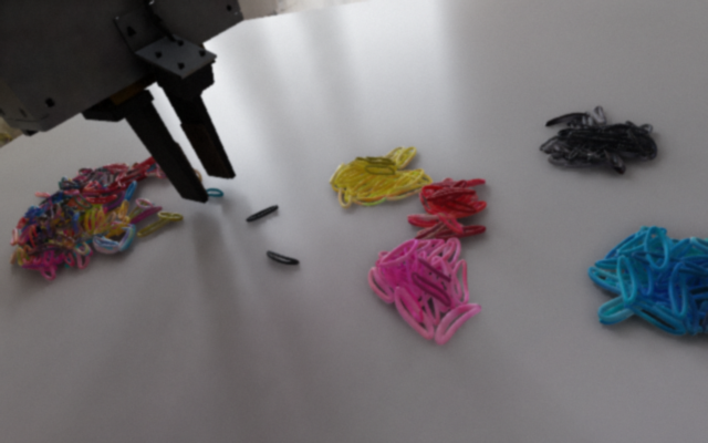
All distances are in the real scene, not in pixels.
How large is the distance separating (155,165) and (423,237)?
0.842ft

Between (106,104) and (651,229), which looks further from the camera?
(106,104)

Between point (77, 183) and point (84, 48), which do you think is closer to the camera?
point (84, 48)

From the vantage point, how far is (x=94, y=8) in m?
0.213

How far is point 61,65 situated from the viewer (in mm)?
205

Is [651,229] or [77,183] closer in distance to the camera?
[651,229]

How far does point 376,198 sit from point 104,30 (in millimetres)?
172

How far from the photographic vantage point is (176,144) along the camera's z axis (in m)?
0.273

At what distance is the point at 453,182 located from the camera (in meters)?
0.256

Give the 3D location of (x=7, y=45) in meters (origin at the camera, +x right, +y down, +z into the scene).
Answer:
(-0.153, -0.077, 0.187)

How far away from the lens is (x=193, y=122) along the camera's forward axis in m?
0.293

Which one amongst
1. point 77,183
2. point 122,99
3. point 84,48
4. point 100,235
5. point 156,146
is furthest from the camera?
point 77,183

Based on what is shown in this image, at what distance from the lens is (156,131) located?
26.0 centimetres

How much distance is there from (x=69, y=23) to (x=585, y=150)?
0.281m

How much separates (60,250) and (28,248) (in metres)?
0.026

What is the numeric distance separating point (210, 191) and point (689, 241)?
0.956 ft

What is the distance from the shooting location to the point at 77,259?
0.292 metres

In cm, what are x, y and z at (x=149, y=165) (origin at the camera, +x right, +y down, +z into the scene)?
(-18.1, -5.0, 37.6)

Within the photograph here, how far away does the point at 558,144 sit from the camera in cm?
26.5

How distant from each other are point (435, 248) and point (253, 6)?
6.694 ft

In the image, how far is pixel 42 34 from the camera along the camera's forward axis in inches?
7.75

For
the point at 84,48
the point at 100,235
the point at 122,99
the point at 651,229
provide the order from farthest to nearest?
1. the point at 100,235
2. the point at 122,99
3. the point at 84,48
4. the point at 651,229

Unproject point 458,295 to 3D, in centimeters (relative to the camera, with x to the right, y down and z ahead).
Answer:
(4.8, 3.4, 19.6)
